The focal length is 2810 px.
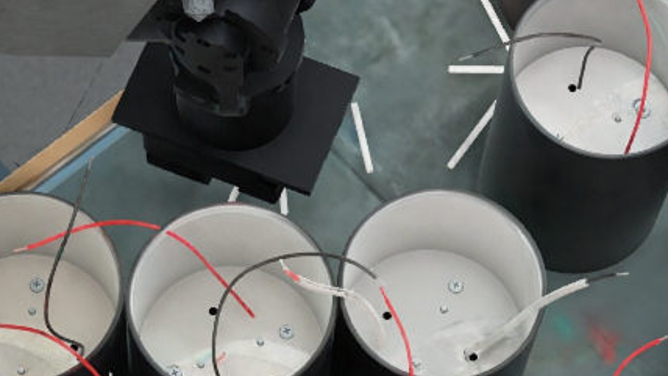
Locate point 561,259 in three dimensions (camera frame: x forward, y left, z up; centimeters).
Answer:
(142.3, -11.5, -3.6)

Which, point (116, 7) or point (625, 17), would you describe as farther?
point (625, 17)

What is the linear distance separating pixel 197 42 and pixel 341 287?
0.14m

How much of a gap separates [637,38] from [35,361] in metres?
0.33

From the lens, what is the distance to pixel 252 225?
4.264 feet

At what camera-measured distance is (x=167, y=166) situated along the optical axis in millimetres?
1359

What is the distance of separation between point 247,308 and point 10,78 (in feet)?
2.56

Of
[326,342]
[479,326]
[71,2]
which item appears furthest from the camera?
[479,326]

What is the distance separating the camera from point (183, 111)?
1324mm

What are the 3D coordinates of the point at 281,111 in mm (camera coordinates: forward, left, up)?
(1312, 24, 36)

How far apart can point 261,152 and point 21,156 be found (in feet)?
2.46

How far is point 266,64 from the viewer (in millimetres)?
1229

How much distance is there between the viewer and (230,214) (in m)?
1.29

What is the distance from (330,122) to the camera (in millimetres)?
1339

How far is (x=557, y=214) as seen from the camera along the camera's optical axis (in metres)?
1.37

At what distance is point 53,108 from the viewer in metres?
2.07

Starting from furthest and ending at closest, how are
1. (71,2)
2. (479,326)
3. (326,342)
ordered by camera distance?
(479,326) > (326,342) > (71,2)

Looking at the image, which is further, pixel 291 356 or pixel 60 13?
pixel 291 356

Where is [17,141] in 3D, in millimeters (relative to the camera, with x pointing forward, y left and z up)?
(2059, 232, 34)

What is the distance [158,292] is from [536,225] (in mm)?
195

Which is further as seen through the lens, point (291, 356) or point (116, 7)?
point (291, 356)

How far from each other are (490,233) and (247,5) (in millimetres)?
189

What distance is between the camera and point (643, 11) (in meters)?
1.32
